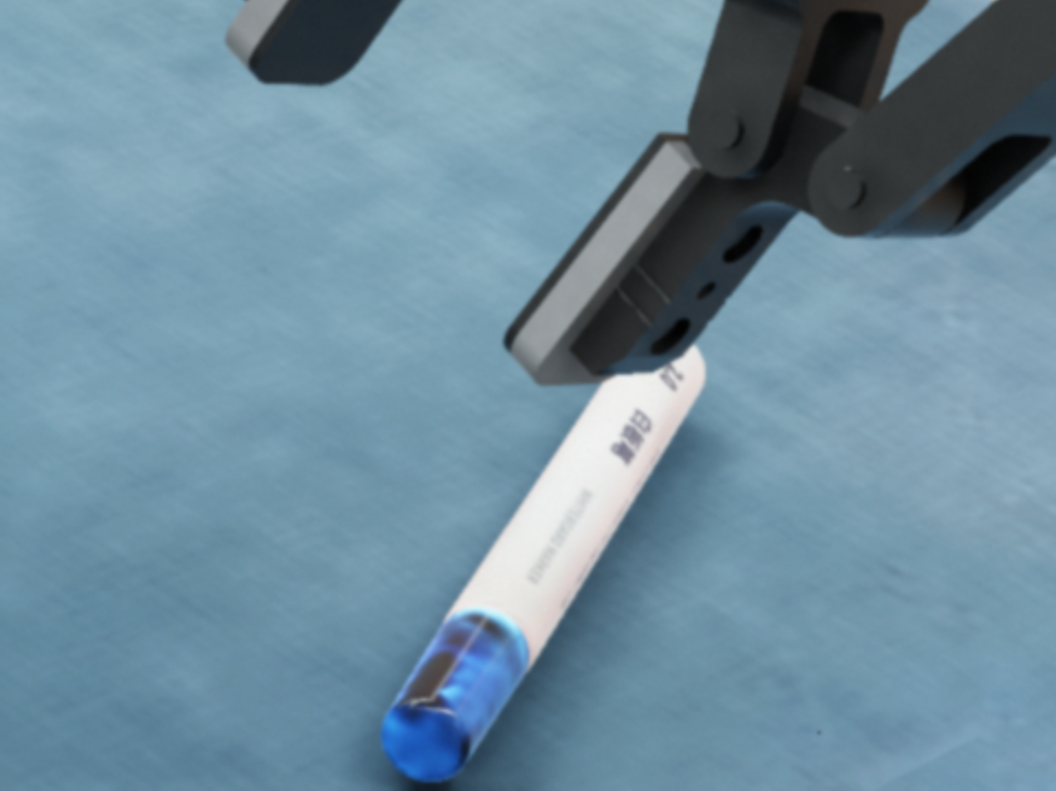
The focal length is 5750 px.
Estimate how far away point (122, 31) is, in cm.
106.4
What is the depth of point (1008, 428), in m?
1.019
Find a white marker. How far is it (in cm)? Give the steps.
Pixel: (578, 496)
Edges: (546, 467), (622, 517)
Size in pixels = √((622 − 546)² + (517 − 467)²) = 91 px
Physical size ≈ 1.5 cm
Depth = focal length × physical size / size in pixels = 5750 × 1.5 / 91 = 94.8 cm
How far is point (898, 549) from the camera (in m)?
0.970
